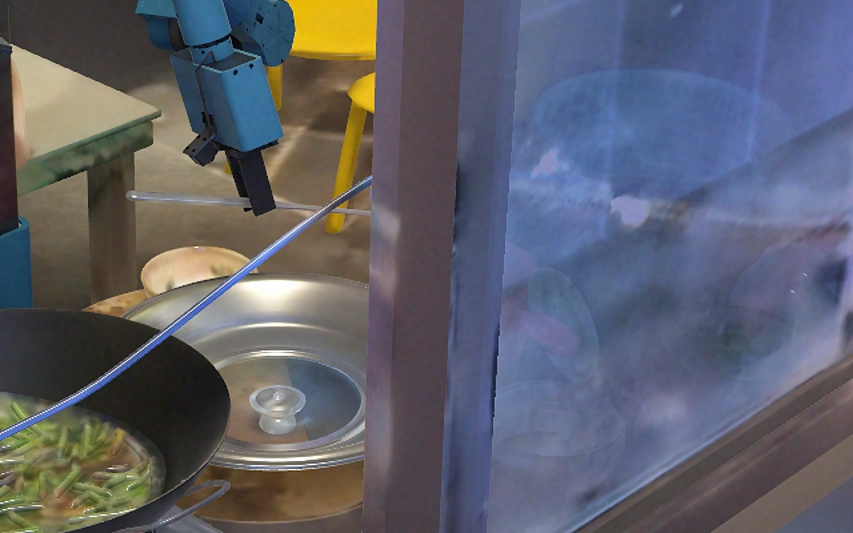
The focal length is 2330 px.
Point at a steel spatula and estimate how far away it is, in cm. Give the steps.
Position in the image: (197, 199)
Endpoints: (125, 195), (249, 202)
Size in the image = √((249 − 125)² + (202 − 195)²) = 124 px
Real size ≈ 13.1 cm
Depth = focal length × real size ÷ size in the image = 2330 × 13.1 ÷ 124 = 246.2 cm
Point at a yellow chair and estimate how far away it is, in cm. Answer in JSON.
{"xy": [360, 88], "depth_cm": 420.5}
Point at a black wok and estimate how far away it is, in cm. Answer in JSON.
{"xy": [175, 419], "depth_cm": 194.9}
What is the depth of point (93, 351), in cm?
201.3
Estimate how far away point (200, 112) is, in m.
2.34
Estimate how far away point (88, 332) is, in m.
2.02
